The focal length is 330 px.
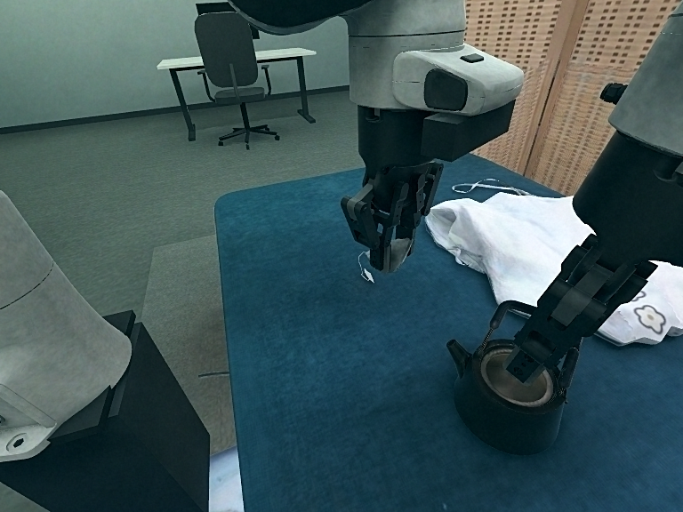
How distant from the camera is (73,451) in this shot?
36.3 centimetres

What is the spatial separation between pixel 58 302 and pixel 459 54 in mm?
414

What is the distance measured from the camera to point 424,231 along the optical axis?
1.987ft

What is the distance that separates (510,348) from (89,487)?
52.7 centimetres

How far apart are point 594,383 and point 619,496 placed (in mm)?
109

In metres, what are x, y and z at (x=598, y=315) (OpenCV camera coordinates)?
(0.125, 0.029, 0.159)

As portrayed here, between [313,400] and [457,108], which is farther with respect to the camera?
[313,400]

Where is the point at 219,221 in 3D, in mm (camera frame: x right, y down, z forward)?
(-252, -70, 676)

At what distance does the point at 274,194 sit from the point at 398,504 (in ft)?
2.101

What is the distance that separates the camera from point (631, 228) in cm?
16.2

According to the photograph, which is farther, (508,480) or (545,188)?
(545,188)

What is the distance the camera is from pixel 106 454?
15.07 inches

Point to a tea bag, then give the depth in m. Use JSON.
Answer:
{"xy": [402, 247], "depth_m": 0.368}

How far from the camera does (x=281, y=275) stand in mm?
525

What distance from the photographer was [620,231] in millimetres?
167

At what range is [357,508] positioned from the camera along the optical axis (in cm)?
27.3

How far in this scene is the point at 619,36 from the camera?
790mm

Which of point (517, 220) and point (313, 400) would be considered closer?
point (313, 400)
